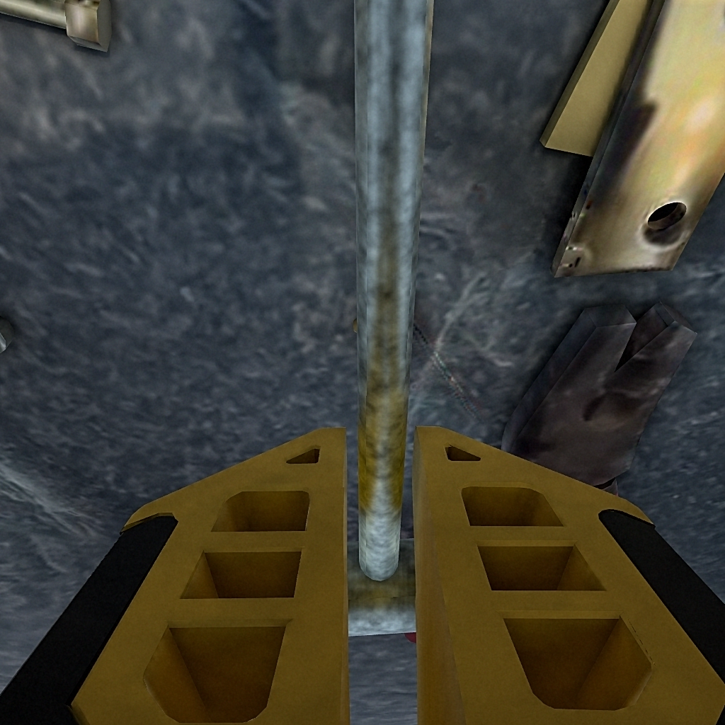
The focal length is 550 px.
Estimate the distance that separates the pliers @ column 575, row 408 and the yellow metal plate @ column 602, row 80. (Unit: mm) The distance of the pliers @ column 575, row 408 from the yellow metal plate @ column 602, row 80 is about 86 millimetres.
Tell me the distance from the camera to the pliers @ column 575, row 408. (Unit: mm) The distance from the camera to the pliers @ column 575, row 408 is 157 millimetres.
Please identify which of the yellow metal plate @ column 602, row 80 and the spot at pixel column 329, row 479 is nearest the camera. Of the yellow metal plate @ column 602, row 80 and the spot at pixel column 329, row 479, nearest the camera position is the spot at pixel column 329, row 479.
